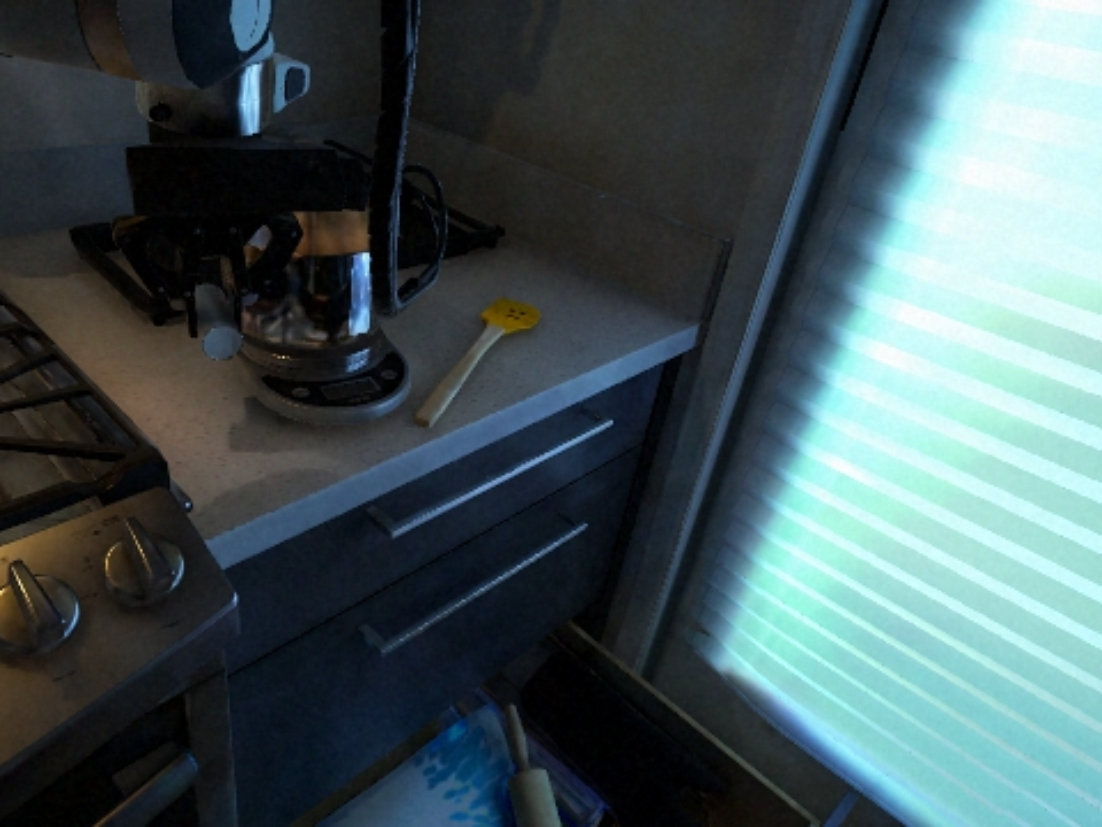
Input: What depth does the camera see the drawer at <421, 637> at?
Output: The camera is 95.6 cm from the drawer at <421, 637>.
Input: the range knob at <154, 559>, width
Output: About 5.2 cm across.
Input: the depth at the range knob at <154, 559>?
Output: It's roughly 51.3 cm from the lens.
